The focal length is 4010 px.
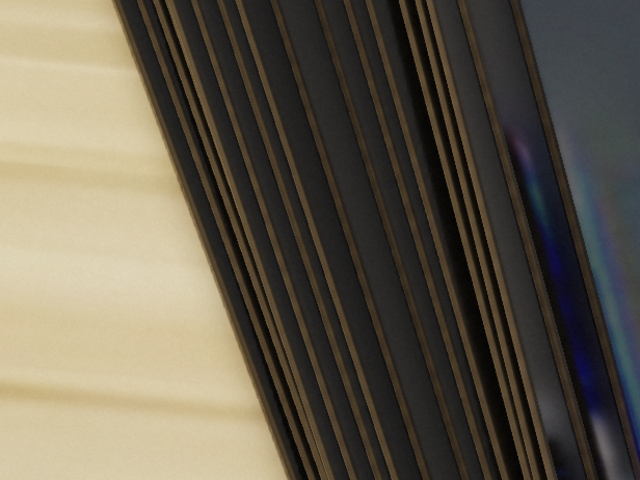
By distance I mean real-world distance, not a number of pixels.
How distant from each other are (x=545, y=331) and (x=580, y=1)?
78 mm

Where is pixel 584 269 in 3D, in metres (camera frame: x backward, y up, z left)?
(-0.704, -0.005, -0.046)

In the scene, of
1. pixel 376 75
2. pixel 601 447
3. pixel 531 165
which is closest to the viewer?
pixel 601 447

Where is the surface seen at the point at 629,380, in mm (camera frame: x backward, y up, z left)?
(-680, -24, -52)

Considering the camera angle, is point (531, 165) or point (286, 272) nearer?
point (531, 165)

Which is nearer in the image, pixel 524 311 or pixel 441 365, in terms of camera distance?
pixel 524 311

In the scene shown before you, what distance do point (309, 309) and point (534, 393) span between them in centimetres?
12.2

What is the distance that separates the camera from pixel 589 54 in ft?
2.434

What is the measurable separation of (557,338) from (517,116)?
57mm

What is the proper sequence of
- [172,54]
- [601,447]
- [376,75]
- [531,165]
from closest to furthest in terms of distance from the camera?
[601,447], [531,165], [376,75], [172,54]

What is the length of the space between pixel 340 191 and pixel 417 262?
0.101 feet

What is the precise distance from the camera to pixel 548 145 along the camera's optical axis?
0.732 metres

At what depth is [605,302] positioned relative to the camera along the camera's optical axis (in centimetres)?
69.4

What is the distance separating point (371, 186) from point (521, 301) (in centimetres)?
10.5

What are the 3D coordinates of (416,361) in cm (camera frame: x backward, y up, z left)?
(-77.4, -2.3, -1.9)

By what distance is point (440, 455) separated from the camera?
75.6cm

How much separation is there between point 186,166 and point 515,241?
0.174 m

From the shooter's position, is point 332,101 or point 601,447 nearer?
point 601,447

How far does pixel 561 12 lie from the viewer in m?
0.750

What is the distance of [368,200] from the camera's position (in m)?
0.807

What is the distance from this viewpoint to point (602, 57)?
0.742 m

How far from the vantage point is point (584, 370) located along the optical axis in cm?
69.0

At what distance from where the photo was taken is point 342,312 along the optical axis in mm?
794
